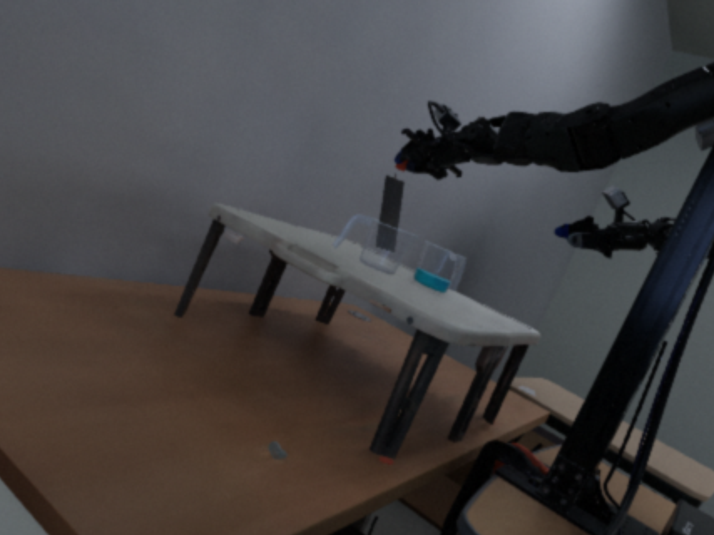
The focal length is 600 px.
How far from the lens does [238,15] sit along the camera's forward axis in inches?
47.10

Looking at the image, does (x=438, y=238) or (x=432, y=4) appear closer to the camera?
(x=432, y=4)

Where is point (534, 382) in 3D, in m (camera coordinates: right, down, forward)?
(0.624, 0.405, 2.107)

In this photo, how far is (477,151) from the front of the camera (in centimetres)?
103.1

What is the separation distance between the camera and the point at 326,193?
1.66 metres

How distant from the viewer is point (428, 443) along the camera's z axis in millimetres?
1013

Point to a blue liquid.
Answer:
[447,266]

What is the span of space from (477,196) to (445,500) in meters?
1.31

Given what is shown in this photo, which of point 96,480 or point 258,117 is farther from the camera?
point 258,117

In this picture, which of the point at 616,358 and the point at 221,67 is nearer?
the point at 616,358

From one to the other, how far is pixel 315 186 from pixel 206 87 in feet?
1.53

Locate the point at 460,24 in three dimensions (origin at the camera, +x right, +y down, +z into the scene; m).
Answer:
(0.317, -0.742, 1.857)

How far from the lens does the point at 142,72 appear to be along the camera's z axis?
3.551 feet

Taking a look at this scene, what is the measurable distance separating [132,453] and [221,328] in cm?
53.7

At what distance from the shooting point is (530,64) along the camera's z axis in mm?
2385

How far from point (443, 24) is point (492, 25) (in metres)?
0.32

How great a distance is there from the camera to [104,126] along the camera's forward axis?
1064 mm

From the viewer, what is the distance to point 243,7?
3.930ft
